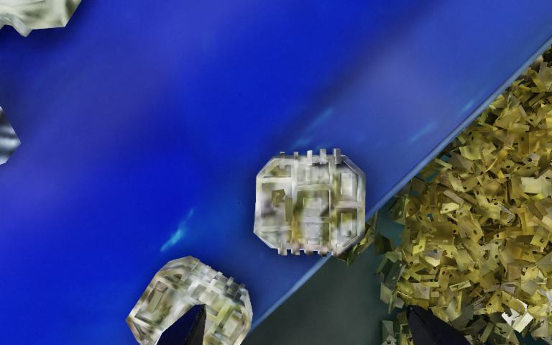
**Question:** Say how far the tool tip is from the whitish block at 313,193. (Unit: cm) Just the number.
**Answer:** 5.3

**Question:** What's the remaining forward stroke to the surface at 29,208 in cm? Just the number.
**Answer:** 5.5

**Question:** Checking alignment with the surface at 29,208: does the arm go left or right?
**Answer:** left

**Question:** Gripper vs the surface at 205,171 in the camera picture: move up or move down to point straight at it?
**Answer:** up

**Question:** From fingertips to the surface at 253,62, what's the distance in cm? Just the number.
**Answer:** 10.8

**Question:** Give the lateral move that would center the gripper on the surface at 205,171. (Unit: cm) Just the number. Count right as positive.
**Answer:** -4.2

